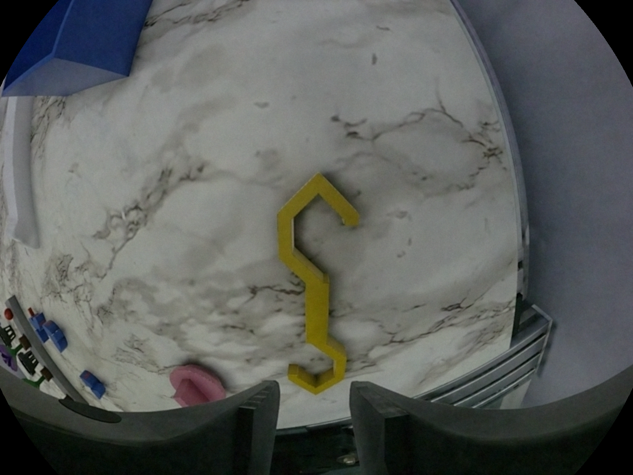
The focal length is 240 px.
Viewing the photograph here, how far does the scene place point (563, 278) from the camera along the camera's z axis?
0.401 ft

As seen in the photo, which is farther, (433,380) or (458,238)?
(433,380)

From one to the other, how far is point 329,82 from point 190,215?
0.299ft

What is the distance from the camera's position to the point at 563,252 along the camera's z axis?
0.118 m

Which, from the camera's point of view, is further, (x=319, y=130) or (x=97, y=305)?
(x=97, y=305)

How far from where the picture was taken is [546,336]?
14.6 centimetres

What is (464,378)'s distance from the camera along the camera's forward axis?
15.2 cm

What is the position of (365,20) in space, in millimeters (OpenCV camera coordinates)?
(23, -103, 80)

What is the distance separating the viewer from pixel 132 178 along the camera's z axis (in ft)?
0.333

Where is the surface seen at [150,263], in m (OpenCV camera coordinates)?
(-0.096, 0.015, 0.116)

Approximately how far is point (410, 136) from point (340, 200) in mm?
46

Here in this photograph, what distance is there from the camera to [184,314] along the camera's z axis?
0.127 metres

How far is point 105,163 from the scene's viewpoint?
9.8 centimetres

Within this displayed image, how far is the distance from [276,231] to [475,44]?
0.662 feet

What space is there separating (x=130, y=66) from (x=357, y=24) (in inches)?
4.79

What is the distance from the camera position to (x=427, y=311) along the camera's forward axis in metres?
0.127

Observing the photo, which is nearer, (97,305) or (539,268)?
(97,305)
